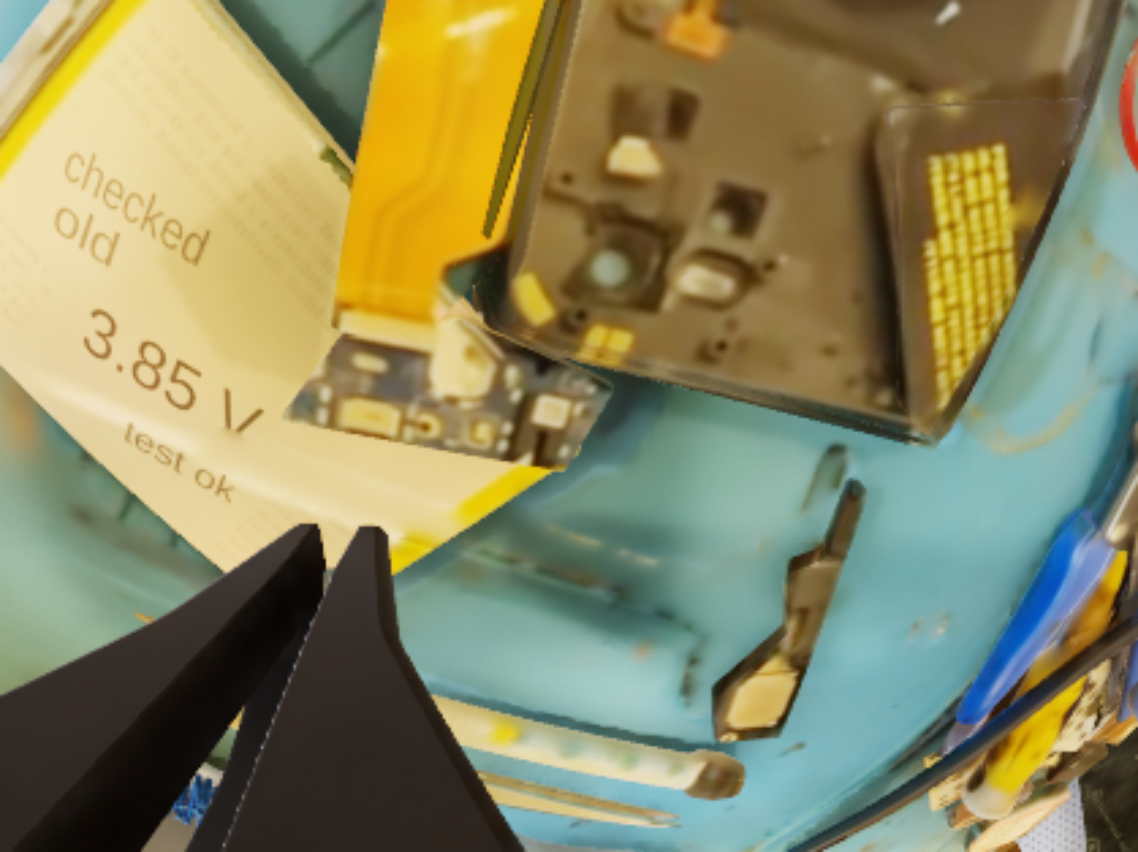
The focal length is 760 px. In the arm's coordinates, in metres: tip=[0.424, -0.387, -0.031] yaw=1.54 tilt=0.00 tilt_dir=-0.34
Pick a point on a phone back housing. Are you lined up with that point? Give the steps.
Phone back housing: at (707, 223)
Where the gripper would land: (360, 497)
Error right in the image ≈ 0.048 m
Error up in the image ≈ 0.042 m
Image right, in the arm's axes = (cos(yaw), sin(yaw)) = (cos(1.54), sin(1.54)) = (0.031, 1.000)
Image up, in the arm's axes = (-sin(yaw), cos(yaw)) = (-1.000, 0.031)
Move = error right · image right + error up · image up = 0.048 · (0.031, 1.000) + 0.042 · (-1.000, 0.031) = (-0.041, 0.049) m
Goal = tip + move = (0.424, -0.387) + (-0.041, 0.049) = (0.383, -0.338) m
Length of the move = √((-0.041)² + 0.049²) = 0.064 m
Lined up (within 0.02 m)? 0.064 ≥ 0.02, so no
